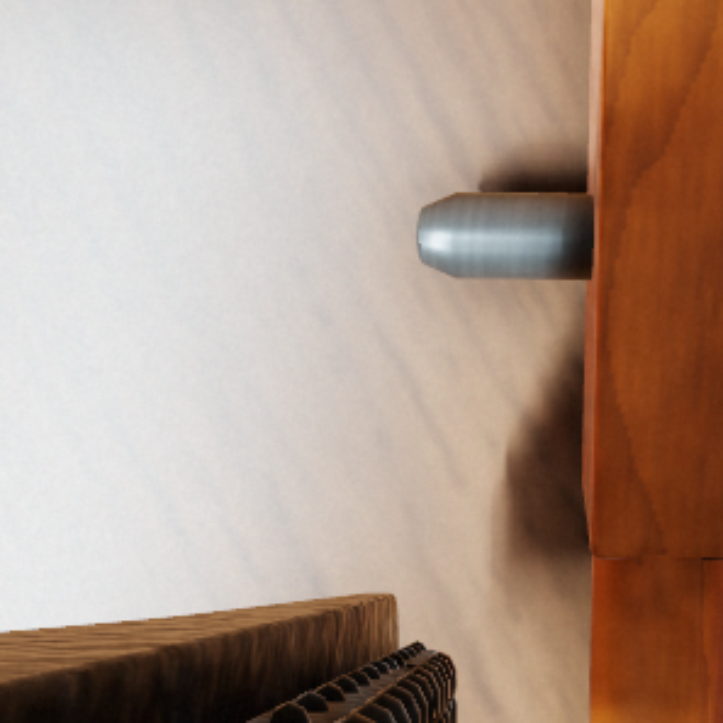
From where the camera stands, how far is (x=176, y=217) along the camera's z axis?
10.2 cm

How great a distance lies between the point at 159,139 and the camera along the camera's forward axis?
0.10 m

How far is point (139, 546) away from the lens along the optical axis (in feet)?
0.36

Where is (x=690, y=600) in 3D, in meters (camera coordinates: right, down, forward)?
(0.025, 0.018, 0.082)

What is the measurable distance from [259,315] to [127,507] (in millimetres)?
23

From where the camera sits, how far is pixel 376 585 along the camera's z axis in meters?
0.11

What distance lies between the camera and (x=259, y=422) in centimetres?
10.5

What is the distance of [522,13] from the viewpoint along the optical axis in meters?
0.09

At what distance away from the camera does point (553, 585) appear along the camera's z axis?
104 millimetres

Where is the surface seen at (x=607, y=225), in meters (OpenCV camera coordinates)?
(0.018, -0.010, 0.077)

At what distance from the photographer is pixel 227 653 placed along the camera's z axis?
4.3cm

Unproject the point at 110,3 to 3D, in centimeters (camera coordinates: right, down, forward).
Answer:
(-2.1, -3.1, 9.9)

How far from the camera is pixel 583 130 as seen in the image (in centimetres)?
9.4
